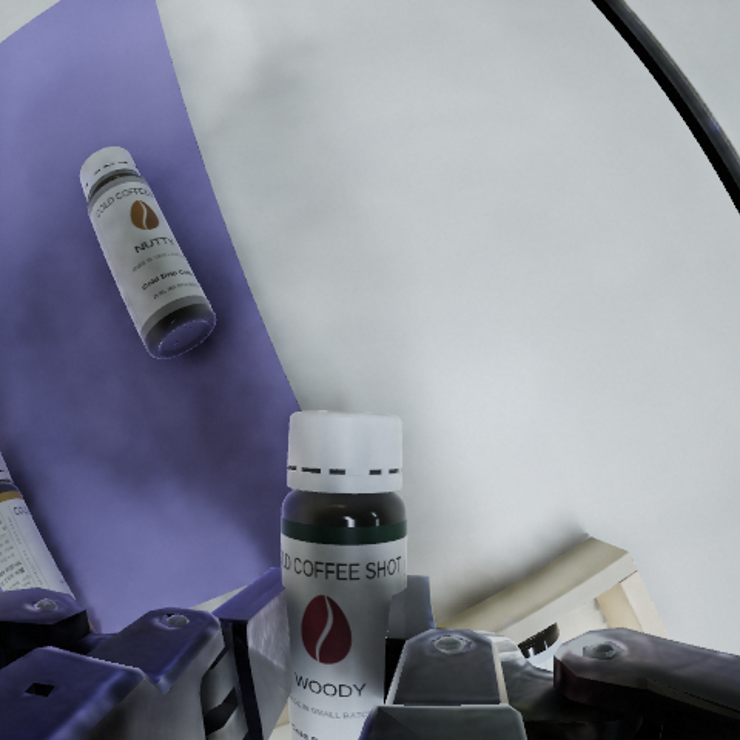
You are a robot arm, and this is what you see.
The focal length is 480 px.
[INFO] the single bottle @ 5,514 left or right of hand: left
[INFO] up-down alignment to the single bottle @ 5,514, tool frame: up: 0.7 centimeters
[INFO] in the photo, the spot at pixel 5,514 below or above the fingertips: above
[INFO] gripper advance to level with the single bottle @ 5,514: 2.1 centimeters
